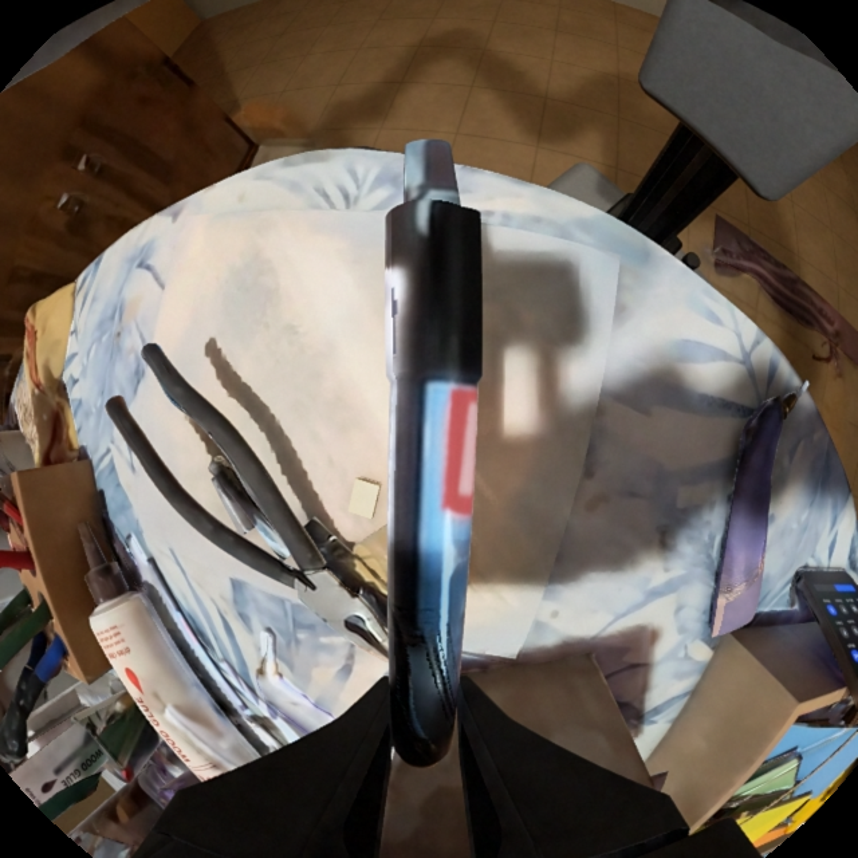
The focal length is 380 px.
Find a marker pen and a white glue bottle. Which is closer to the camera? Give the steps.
Marker pen: at (424, 240), depth ≈ 7.7 cm
White glue bottle: at (126, 630), depth ≈ 17.8 cm
Comparison: 7.7 < 17.8
Closer to the camera: marker pen
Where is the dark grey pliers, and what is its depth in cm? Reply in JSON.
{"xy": [349, 605], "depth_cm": 16.0}
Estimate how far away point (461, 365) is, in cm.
7.9
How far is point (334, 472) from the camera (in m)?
0.192
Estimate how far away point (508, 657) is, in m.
0.183
